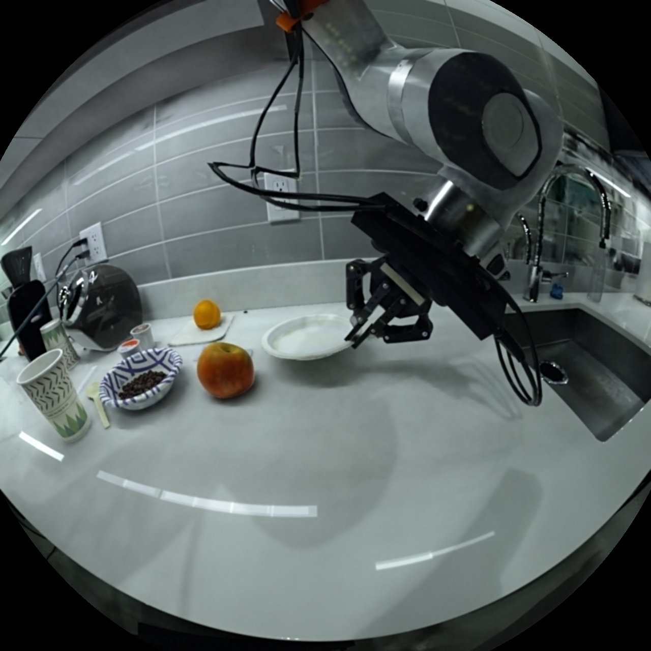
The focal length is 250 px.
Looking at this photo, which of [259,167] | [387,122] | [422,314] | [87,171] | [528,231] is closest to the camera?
[387,122]

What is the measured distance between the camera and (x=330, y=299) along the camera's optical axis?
0.589 metres

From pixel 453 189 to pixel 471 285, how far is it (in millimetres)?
89

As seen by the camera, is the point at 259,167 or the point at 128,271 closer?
the point at 259,167

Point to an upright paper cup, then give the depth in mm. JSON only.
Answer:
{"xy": [57, 397], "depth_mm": 178}

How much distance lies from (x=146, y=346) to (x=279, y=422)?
360mm

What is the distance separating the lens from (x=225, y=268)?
0.565 metres

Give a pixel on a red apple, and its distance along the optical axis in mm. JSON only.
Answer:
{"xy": [229, 373], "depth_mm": 284}

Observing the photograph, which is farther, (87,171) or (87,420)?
(87,171)

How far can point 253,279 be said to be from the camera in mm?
561

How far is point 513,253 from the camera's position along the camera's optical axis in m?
0.558

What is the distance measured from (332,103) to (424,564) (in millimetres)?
729

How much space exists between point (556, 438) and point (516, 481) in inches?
3.46

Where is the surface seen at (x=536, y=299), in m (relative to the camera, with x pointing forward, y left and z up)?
(0.521, -0.585, 0.071)

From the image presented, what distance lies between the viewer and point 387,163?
47.0 centimetres

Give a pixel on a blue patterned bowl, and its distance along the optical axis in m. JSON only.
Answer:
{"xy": [113, 385], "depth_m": 0.289}

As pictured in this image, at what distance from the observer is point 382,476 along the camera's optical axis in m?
0.195

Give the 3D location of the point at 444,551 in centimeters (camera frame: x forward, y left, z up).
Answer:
(11.9, -8.9, -17.0)

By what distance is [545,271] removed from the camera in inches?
19.63

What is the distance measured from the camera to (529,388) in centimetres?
26.0
